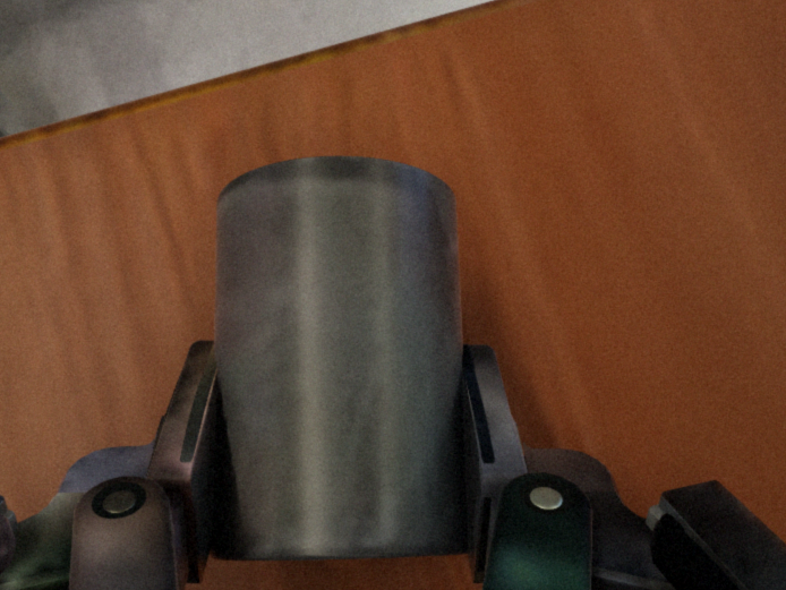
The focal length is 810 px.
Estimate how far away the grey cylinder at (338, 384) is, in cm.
12.3
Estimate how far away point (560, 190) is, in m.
0.189
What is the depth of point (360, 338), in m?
0.121
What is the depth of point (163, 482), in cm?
11.0
